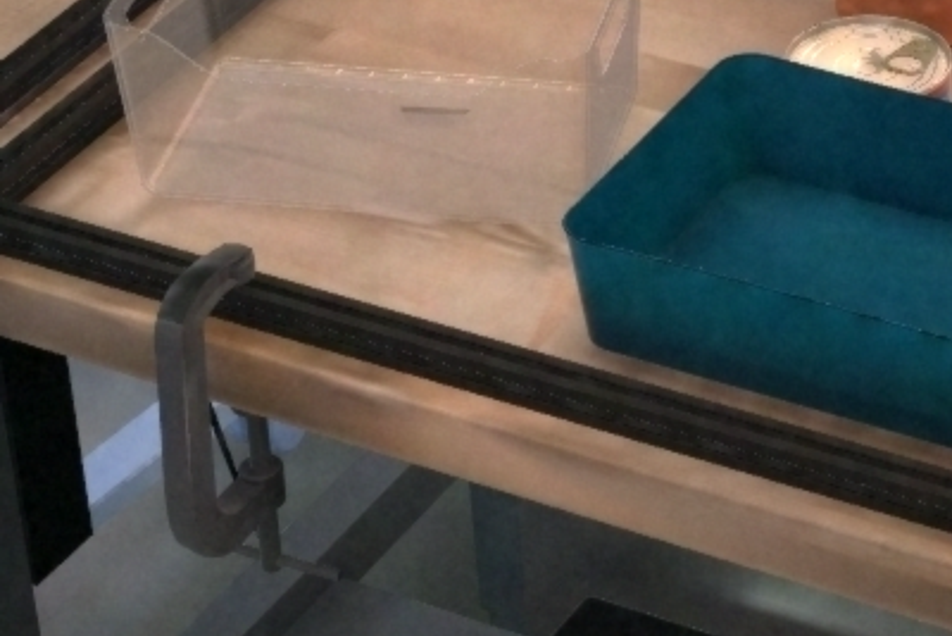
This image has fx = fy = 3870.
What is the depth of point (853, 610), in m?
2.991
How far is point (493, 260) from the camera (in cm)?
190.5
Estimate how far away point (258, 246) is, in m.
1.921
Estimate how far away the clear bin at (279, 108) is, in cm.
194.6
